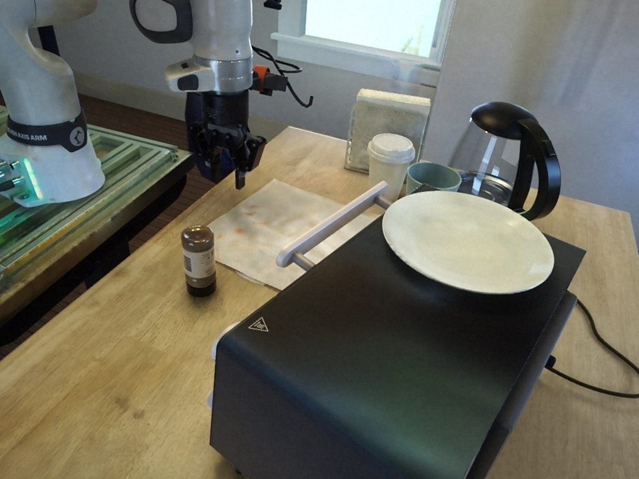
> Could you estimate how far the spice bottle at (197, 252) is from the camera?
The spice bottle at (197, 252) lies at roughly 65.7 cm from the camera.
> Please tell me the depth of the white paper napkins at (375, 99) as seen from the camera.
The z-distance from the camera to the white paper napkins at (375, 99) is 94.8 cm.
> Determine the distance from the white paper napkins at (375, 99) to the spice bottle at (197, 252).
The segment joining the white paper napkins at (375, 99) and the spice bottle at (197, 252) has a length of 49.8 cm.
